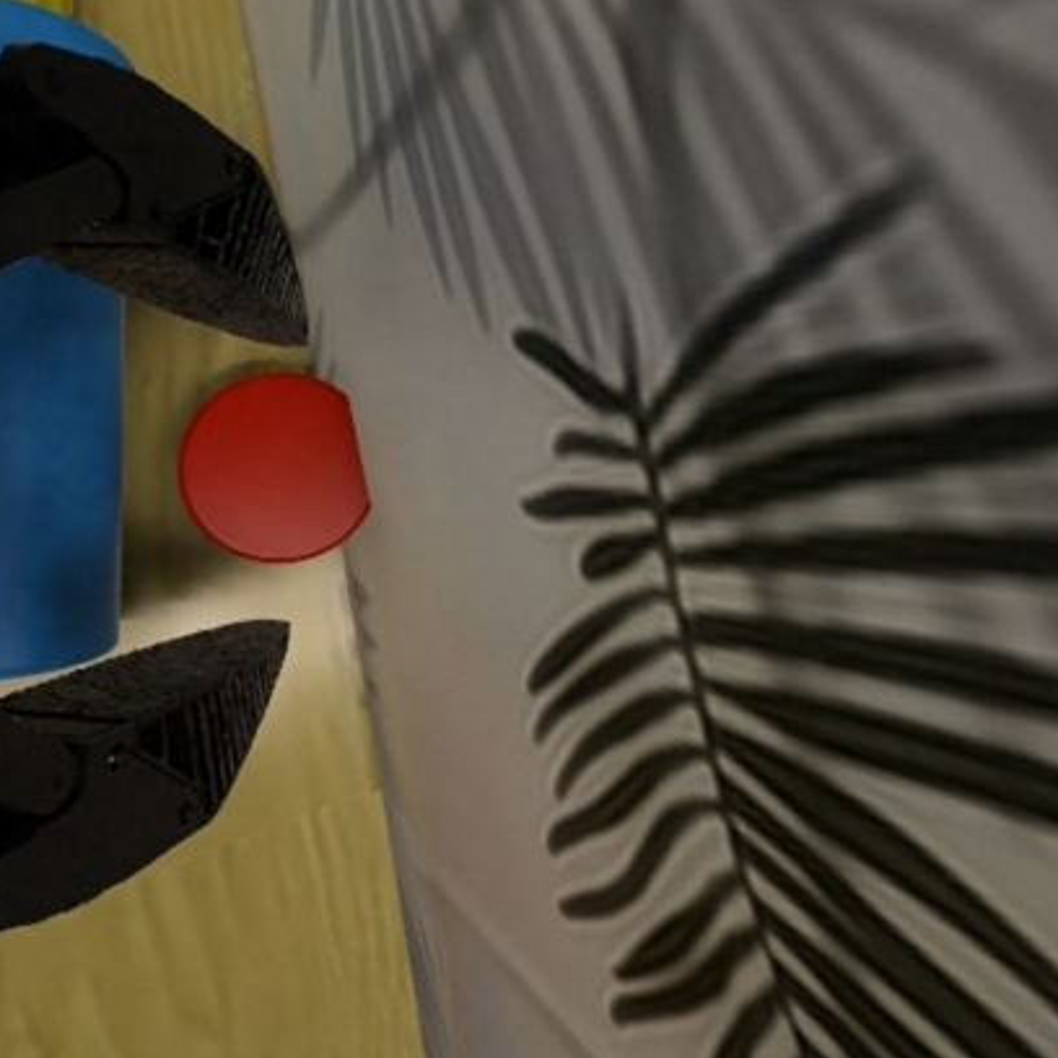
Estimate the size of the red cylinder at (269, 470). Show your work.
True size ≈ 5.3 cm
Edges: (249, 376), (289, 562)
Size in the image = √((289 − 249)² + (562 − 376)²) = 190 px
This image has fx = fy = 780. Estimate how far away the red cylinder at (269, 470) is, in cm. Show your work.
Depth = focal length × true size ÷ size in the image = 780 × 5.3 ÷ 190 = 21.8 cm
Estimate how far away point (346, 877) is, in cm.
25.8
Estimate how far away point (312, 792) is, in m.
0.25
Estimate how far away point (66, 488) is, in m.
0.19
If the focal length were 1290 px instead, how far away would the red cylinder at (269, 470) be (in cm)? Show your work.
Depth = focal length × true size ÷ size in the image = 1290 × 5.3 ÷ 190 = 36.0 cm
